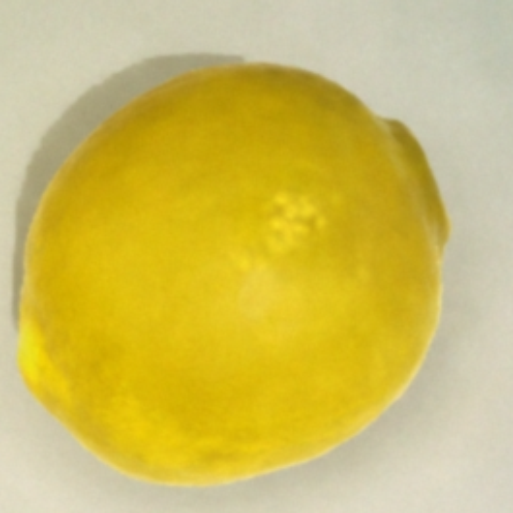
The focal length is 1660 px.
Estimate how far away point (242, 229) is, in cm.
25.3
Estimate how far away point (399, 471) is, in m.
0.300
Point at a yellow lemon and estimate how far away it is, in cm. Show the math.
Location: (246, 237)
Edge pixels: (207, 485), (259, 62)
Size in the image = sqrt((259 - 207)^2 + (485 - 62)^2) = 426 px
True size: about 7.0 cm
Distance = focal length * true size / size in the image = 1660 * 7.0 / 426 = 27.3 cm
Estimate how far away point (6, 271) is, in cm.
34.6
